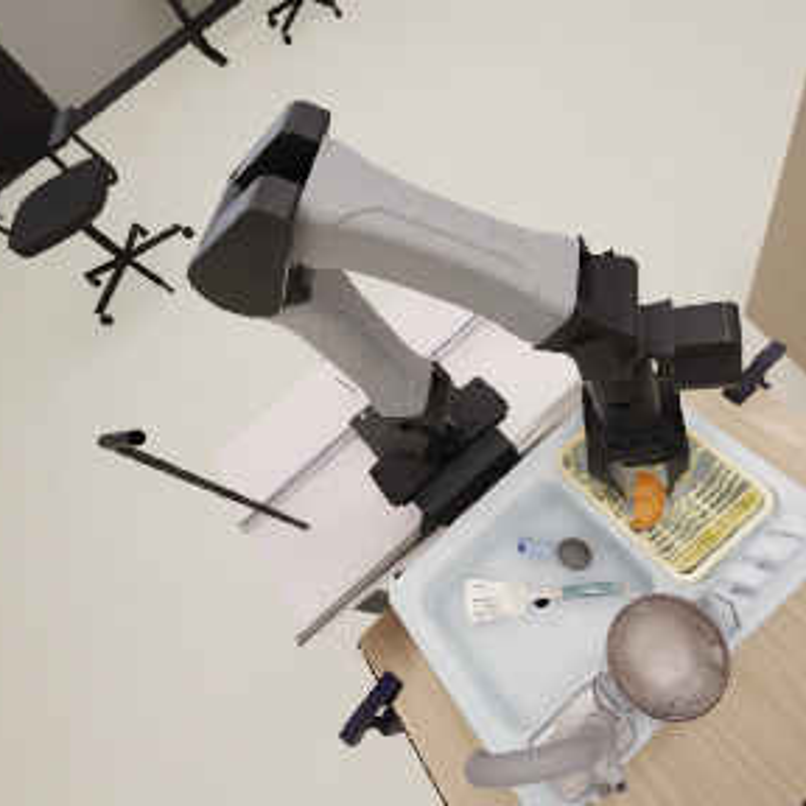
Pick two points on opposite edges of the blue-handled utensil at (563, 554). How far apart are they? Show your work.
True span ≈ 8.1 cm
Edge pixels: (521, 554), (593, 554)
Span in the image = 593 - 521 = 72 px
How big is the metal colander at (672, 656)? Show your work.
True span ≈ 9.9 cm
Edge pixels: (607, 656), (729, 656)
Span in the image = 729 - 607 = 122 px
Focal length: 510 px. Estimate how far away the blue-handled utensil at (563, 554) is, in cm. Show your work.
Distance from the camera = focal length × true span / span in the image = 510 × 8.1 / 72 = 57.4 cm
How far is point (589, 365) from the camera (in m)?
0.372
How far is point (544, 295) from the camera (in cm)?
32.7
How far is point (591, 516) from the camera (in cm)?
54.6
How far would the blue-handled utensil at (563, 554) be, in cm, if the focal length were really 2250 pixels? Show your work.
Distance from the camera = focal length × true span / span in the image = 2250 × 8.1 / 72 = 253.1 cm
